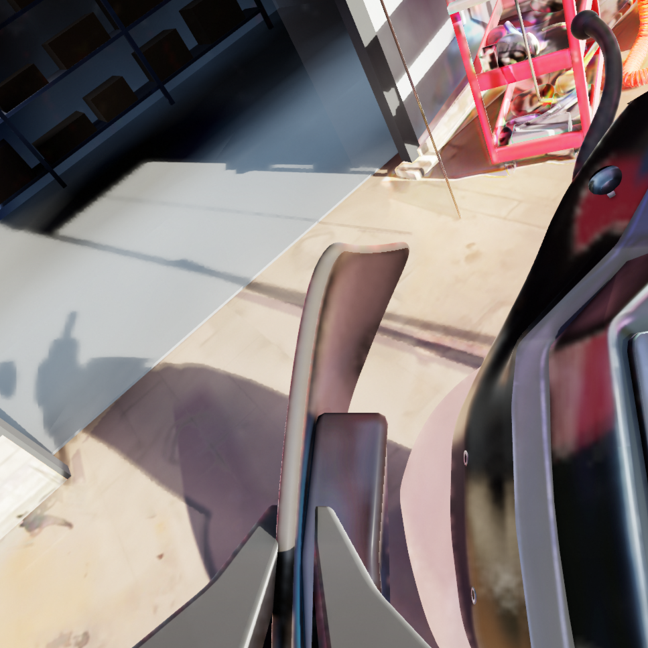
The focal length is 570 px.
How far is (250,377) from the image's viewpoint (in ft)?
6.82

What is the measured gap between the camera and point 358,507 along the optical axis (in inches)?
6.59

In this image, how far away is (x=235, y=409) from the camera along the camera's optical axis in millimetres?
1999

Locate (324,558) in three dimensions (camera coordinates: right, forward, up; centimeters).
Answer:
(0.0, 8.3, -3.4)

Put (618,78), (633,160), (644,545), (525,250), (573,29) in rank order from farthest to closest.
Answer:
(525,250)
(573,29)
(618,78)
(633,160)
(644,545)

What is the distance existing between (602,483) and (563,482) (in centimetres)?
1.6

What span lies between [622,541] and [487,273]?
175.2cm

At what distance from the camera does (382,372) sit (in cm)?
180.4

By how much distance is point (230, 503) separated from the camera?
171.4 cm

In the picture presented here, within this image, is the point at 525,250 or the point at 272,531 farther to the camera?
the point at 525,250

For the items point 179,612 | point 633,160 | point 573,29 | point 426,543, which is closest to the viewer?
point 179,612

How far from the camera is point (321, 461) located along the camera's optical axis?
0.17m

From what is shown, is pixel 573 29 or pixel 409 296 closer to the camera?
pixel 573 29

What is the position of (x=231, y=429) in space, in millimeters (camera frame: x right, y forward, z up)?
(-316, 1935, -362)

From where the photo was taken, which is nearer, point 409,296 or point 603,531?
point 603,531

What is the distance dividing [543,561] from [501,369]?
0.302 feet

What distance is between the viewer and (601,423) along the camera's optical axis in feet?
0.76

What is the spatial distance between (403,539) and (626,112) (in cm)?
127.1

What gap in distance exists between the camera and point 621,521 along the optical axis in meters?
0.22

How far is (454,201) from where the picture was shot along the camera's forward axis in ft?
6.38

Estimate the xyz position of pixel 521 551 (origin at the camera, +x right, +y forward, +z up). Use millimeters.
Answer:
(82, 236, -94)

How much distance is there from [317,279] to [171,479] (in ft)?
6.36

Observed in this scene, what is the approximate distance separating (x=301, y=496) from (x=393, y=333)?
1.75 metres
